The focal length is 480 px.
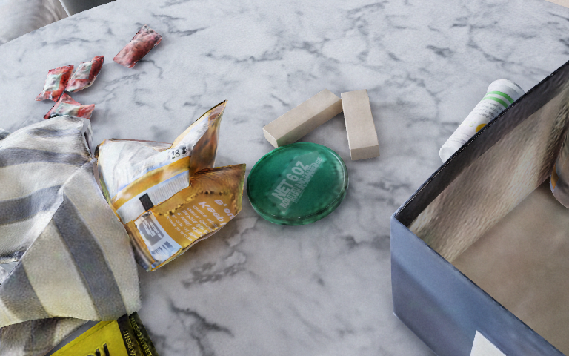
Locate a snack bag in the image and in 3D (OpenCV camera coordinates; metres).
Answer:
(149, 199), at (-0.097, 0.015, 0.349)

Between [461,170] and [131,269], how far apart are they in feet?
0.80

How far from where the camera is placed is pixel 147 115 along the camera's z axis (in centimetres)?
51.9

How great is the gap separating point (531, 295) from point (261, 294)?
183 millimetres

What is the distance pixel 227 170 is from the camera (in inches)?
15.12

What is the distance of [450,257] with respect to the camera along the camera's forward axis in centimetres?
33.7

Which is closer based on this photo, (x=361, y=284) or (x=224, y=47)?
(x=361, y=284)

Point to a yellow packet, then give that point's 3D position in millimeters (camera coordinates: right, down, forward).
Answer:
(134,317), at (-112, 104, 362)

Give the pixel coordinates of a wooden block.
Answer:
[310,116]

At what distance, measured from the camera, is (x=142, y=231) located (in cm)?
35.8

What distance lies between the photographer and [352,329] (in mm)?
327

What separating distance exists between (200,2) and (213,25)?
0.224ft

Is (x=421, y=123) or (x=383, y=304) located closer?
(x=383, y=304)

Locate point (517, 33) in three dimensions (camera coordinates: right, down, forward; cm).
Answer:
(23.7, -14.6, 49.2)

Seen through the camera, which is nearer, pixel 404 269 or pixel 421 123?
pixel 404 269

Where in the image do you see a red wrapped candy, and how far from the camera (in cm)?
(132, 57), 58.3 cm

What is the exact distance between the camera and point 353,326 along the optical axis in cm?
32.8

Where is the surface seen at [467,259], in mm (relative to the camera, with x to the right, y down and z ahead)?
(129, 58, 341)

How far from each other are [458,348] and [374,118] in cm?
23.8

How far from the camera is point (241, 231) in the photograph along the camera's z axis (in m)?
0.40

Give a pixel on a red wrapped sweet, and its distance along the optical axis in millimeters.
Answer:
(53, 84), 579 millimeters

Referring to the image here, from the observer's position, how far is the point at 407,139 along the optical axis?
42.7 centimetres

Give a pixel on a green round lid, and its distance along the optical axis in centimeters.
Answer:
(307, 180), 41.0 centimeters
